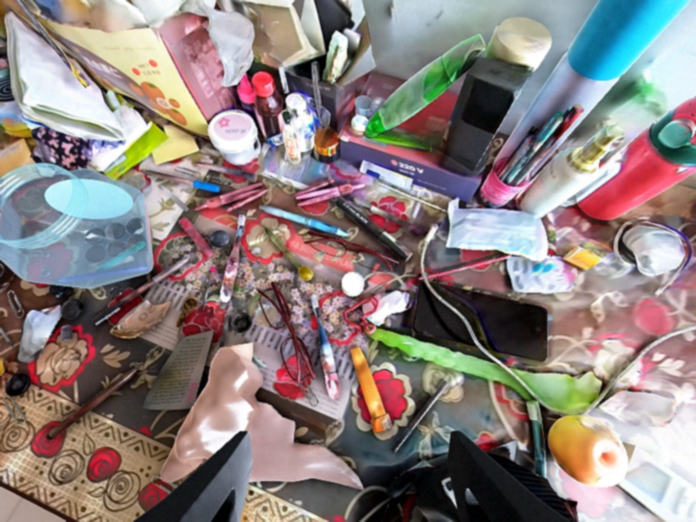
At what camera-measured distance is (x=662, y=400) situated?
366 mm

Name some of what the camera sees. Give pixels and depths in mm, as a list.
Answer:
- white plastic wrapper [33, 343]: 393 mm
- white bottle [560, 178]: 383 mm
- clear blue plastic jar [65, 215]: 311 mm
- dark red eyeglasses [268, 302]: 415 mm

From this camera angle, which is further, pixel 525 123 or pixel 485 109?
pixel 525 123

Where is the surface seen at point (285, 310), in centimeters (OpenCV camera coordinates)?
(-8.0, 6.3, 39.5)

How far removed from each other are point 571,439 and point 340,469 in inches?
9.71

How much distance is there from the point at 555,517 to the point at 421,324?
1.141 feet

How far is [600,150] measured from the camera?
34.2 cm

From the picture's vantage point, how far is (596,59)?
0.30 m

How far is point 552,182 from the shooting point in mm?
395

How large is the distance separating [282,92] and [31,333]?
46.3 cm

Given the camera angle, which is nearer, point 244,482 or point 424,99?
point 244,482

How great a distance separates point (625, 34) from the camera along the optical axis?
27.5 cm

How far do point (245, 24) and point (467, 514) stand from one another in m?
0.45

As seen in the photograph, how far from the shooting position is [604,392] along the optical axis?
1.222 feet

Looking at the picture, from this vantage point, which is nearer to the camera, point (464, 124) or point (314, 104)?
point (464, 124)

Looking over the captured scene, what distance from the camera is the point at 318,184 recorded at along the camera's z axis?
0.48 metres

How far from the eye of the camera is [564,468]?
0.33 metres

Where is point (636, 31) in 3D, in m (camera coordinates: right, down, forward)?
(0.250, -0.199, 0.270)
